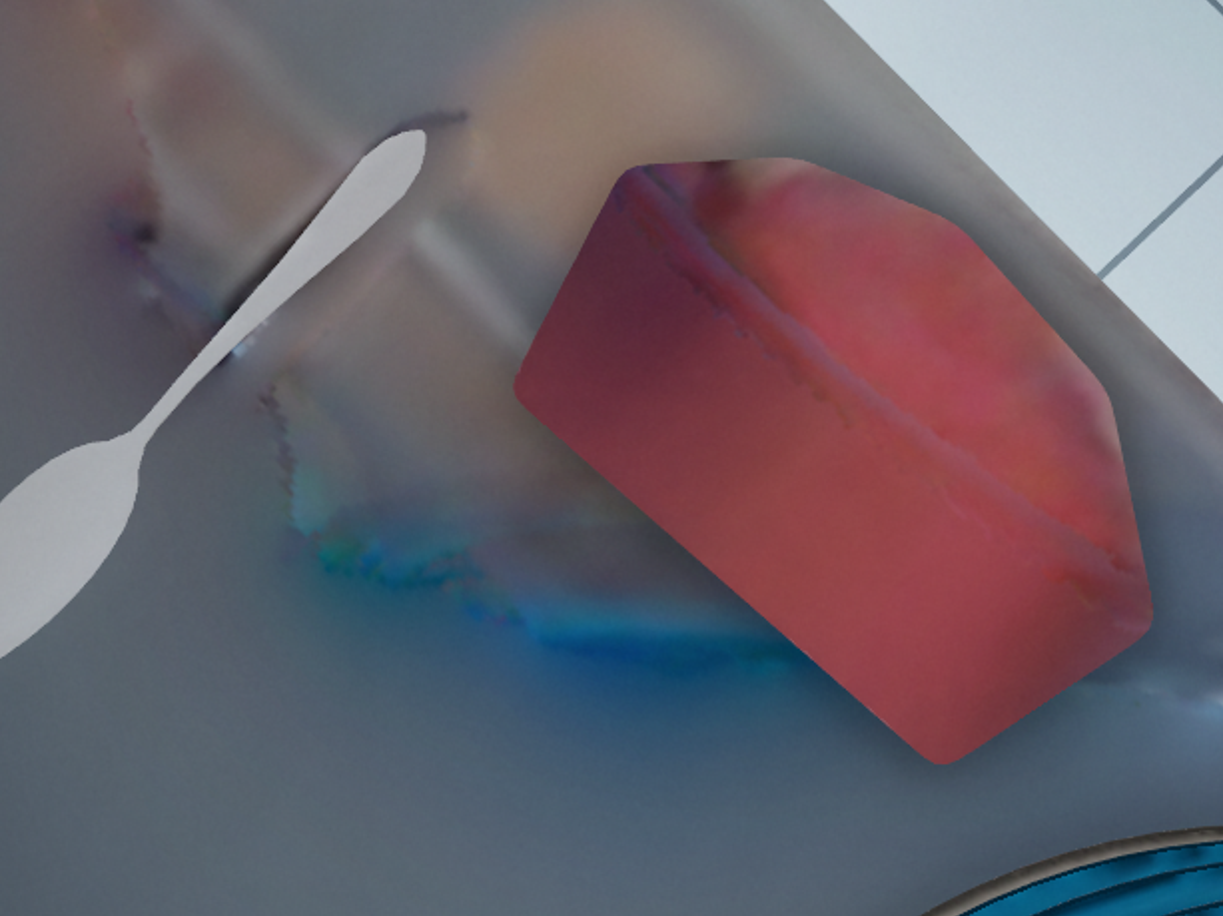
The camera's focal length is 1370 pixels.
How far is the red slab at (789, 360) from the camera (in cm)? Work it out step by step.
True size ≈ 13.5 cm
Edge pixels: (606, 199), (1121, 650)
Size in the image = sqrt((1121 - 606)^2 + (650 - 199)^2) = 685 px
Depth = focal length * true size / size in the image = 1370 * 13.5 / 685 = 27.0 cm
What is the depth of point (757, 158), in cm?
27.7
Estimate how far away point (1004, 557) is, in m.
0.263
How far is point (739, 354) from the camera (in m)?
0.267
